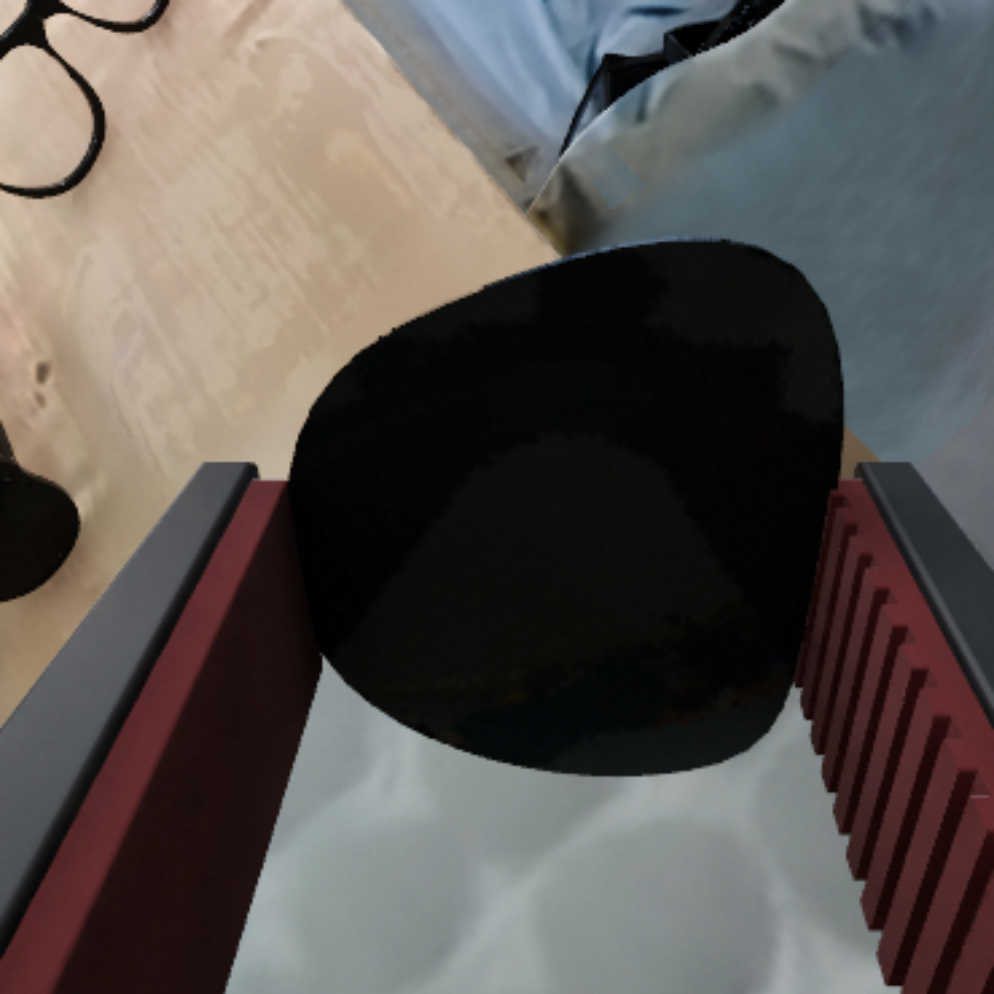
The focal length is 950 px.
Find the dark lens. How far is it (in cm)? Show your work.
Location: (554, 560)
Opposite edges: (290, 506), (827, 506)
Span in the image = 827 - 290 = 537 px
True span: about 4.4 cm
Depth = focal length * true span / span in the image = 950 * 4.4 / 537 = 7.8 cm
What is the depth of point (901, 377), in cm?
61.5
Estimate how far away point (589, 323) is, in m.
0.069
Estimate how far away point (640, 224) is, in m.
0.353
